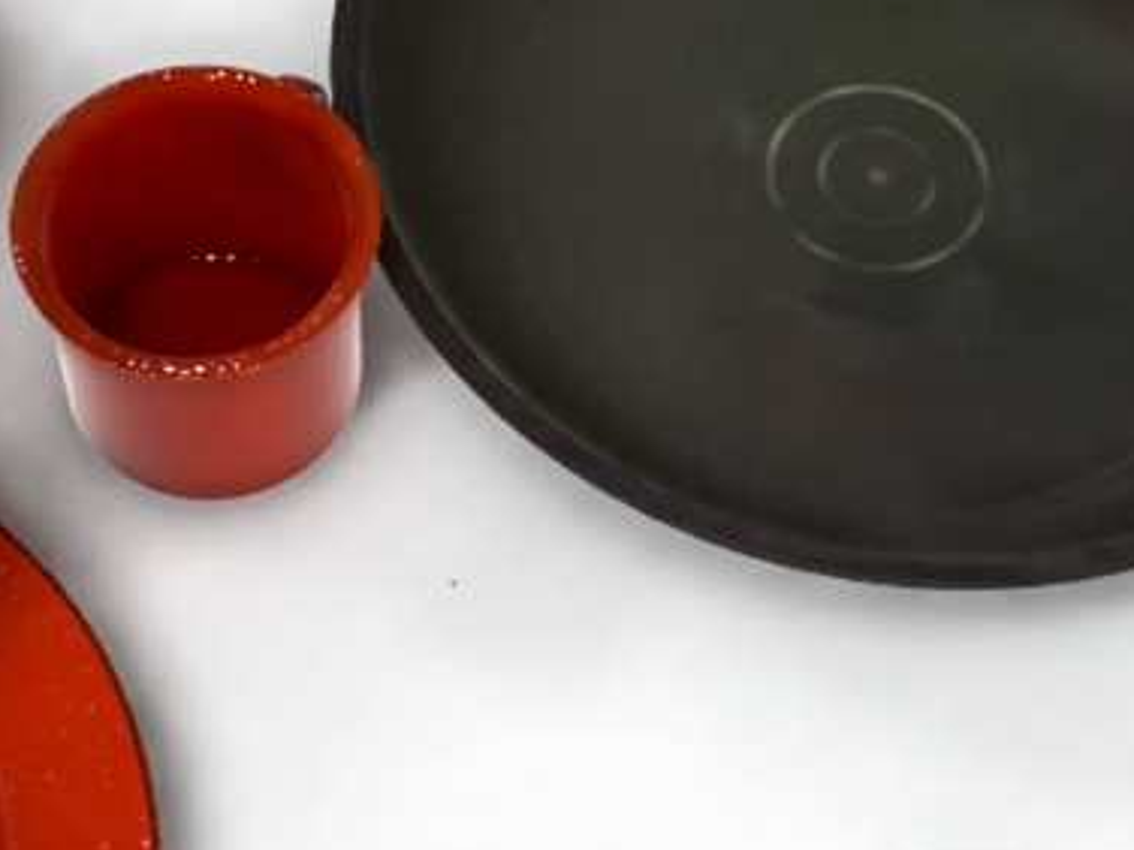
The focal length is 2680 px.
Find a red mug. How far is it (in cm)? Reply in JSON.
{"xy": [164, 245], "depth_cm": 74.5}
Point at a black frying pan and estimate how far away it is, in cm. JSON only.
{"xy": [1005, 94], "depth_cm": 78.0}
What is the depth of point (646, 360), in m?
0.734
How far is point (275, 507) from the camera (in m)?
0.716
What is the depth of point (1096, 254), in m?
0.752
